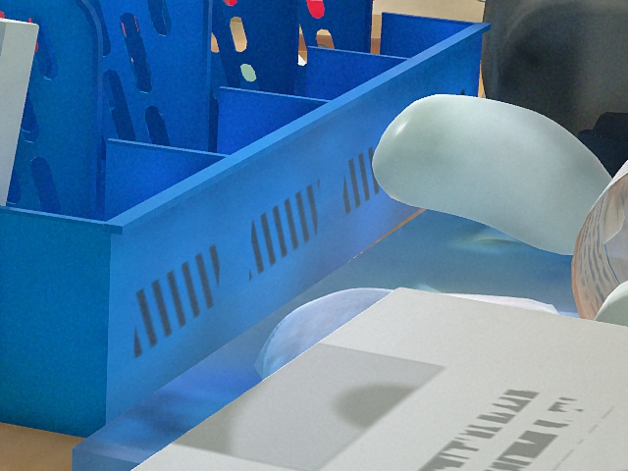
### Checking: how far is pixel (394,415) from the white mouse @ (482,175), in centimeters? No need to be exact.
About 27 cm, straight-line.

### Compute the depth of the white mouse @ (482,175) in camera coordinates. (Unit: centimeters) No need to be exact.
That's 68 cm.

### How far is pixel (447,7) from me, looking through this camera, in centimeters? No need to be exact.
It's roughly 113 cm from the lens.

